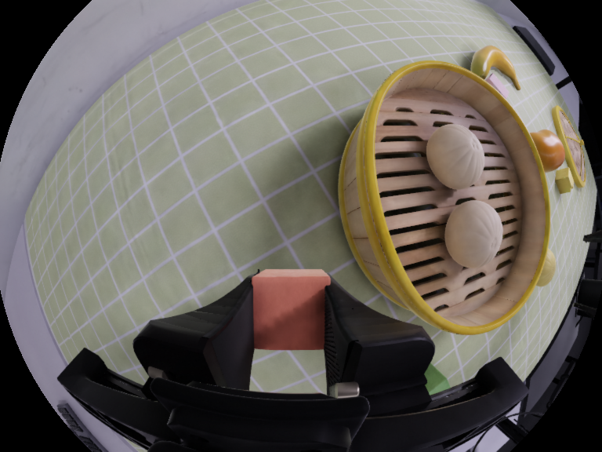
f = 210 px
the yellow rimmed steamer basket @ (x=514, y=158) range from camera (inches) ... 5.5
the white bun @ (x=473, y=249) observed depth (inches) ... 4.3
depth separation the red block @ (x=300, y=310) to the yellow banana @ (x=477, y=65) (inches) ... 2.8
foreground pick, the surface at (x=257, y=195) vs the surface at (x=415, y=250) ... surface at (x=415, y=250)
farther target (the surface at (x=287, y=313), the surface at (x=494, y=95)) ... surface at (x=494, y=95)
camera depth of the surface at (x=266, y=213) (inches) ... 6.5
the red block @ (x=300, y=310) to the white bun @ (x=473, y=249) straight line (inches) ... 4.7
